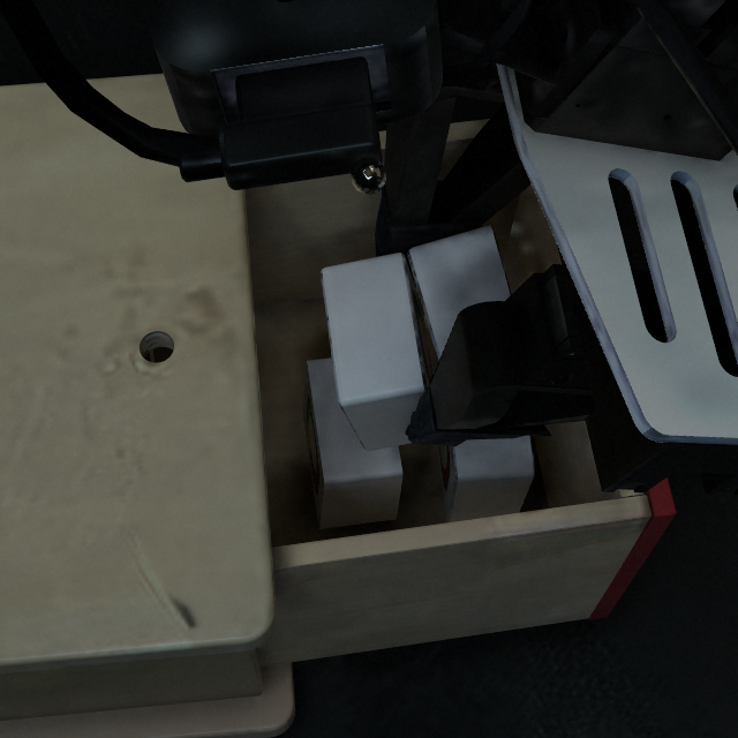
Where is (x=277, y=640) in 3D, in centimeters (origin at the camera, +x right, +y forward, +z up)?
(-2.4, 46.5, -7.1)

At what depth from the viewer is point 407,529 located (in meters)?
0.41

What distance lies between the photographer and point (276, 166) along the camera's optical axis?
28.4 centimetres

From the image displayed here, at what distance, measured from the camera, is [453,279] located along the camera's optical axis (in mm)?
427

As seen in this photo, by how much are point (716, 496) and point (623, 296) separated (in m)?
0.21

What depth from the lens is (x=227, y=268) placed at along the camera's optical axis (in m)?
0.43

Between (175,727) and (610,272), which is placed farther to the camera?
(175,727)

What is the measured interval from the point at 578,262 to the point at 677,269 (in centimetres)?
2.3

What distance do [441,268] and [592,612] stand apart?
0.12m

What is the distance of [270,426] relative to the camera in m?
0.51

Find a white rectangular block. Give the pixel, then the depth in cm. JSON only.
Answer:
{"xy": [386, 400], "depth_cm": 42.3}

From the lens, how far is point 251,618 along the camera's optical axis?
392 millimetres

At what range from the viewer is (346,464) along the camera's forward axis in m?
0.47

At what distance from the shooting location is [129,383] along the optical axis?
41.5cm

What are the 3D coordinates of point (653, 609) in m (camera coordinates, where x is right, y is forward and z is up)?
(0.081, 0.505, -0.069)

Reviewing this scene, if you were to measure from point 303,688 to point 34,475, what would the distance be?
4.95 inches

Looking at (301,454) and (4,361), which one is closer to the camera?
(4,361)

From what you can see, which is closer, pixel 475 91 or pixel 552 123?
pixel 552 123
